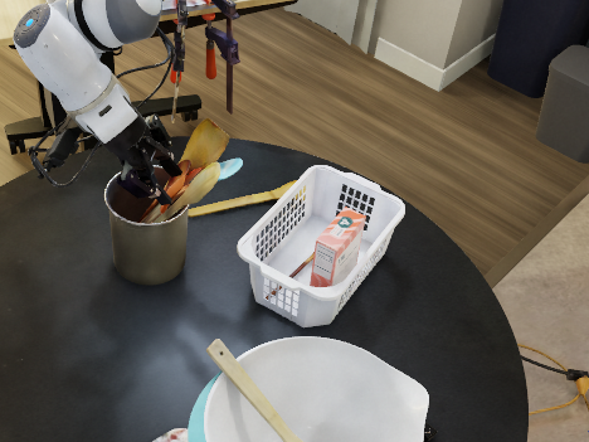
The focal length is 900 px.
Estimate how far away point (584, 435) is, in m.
2.287
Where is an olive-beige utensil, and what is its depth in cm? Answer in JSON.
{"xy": [207, 174], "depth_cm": 139.5}
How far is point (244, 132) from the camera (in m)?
3.067
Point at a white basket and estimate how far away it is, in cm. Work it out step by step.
Location: (283, 260)
Edge pixels: (265, 306), (364, 179)
Size in the image = √((364 − 265)² + (306 − 179)²) = 161 px
Physical size ≈ 29.5 cm
Distance = focal length × physical size ÷ size in the image = 900 × 29.5 ÷ 161 = 164.9 cm
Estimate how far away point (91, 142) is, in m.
2.005
